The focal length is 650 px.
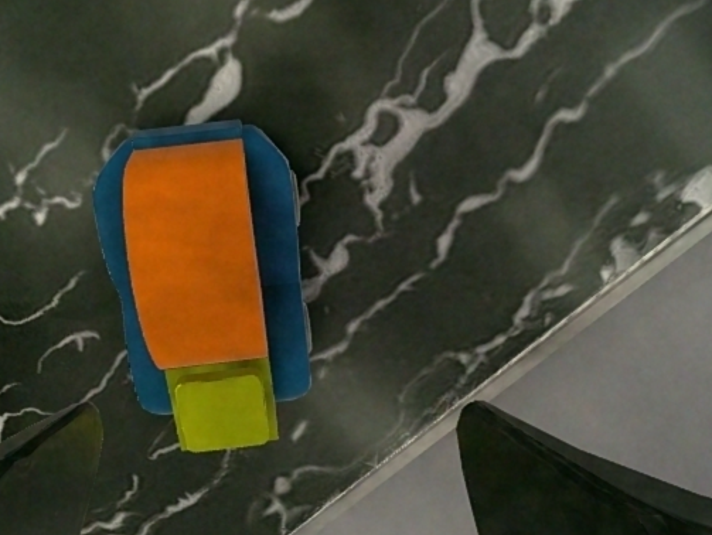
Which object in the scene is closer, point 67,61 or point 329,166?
point 67,61

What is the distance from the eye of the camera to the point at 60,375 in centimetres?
23.0

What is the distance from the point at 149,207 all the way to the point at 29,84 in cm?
6.7

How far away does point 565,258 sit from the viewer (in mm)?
244

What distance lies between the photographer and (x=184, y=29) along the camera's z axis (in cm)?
18.9

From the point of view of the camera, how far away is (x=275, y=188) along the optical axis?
185mm

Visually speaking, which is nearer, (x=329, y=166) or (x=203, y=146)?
(x=203, y=146)

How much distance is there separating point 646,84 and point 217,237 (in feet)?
0.492

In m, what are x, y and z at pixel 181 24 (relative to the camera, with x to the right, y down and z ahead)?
(-0.052, -0.072, 0.189)

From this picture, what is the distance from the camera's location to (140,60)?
0.626 feet

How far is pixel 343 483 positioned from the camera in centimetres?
27.3

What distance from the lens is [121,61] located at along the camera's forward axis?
190mm

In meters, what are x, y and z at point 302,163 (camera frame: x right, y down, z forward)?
(-0.018, -0.034, 0.213)

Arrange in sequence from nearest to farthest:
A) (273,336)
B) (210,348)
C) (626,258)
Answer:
(210,348), (273,336), (626,258)

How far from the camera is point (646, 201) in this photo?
0.787 feet

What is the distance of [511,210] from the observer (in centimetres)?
23.3

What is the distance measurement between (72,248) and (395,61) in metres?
0.122

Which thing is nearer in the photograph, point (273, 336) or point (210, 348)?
point (210, 348)

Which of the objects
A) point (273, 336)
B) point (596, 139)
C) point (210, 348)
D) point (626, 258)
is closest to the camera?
point (210, 348)

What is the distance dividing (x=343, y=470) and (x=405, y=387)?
4.7cm

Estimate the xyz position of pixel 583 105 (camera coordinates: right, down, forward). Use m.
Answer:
(0.073, -0.052, 0.221)

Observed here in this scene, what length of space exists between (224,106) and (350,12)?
47 millimetres

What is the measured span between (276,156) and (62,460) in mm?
102
